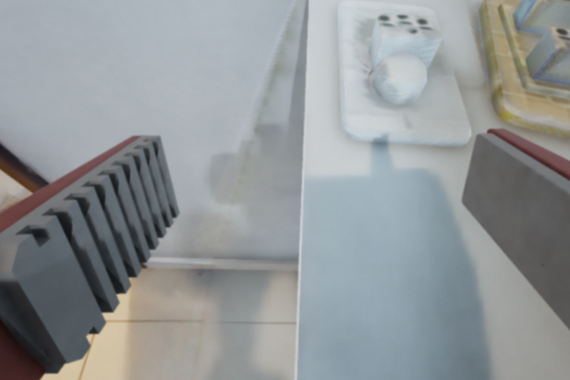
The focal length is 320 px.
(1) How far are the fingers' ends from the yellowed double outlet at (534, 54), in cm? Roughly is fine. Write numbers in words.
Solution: Sixteen centimetres
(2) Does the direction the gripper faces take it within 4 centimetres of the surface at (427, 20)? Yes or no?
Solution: No
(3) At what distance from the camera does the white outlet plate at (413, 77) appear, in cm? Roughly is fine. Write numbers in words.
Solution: Fifteen centimetres
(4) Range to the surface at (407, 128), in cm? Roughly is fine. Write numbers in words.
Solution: Fifteen centimetres
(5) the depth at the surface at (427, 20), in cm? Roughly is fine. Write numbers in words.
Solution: Sixteen centimetres
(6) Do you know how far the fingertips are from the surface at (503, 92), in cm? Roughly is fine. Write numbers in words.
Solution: Fourteen centimetres
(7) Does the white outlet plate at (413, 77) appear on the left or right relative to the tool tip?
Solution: Right
